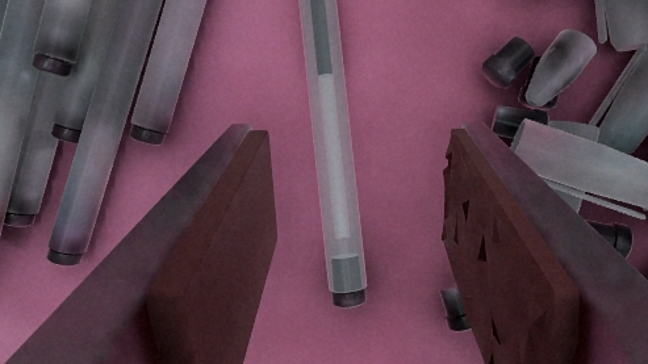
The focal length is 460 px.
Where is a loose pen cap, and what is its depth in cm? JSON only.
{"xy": [600, 162], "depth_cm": 9.1}
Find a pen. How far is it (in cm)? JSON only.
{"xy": [192, 3], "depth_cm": 11.8}
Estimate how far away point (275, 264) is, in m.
0.123
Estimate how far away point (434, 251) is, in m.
0.116
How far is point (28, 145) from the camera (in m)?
0.124
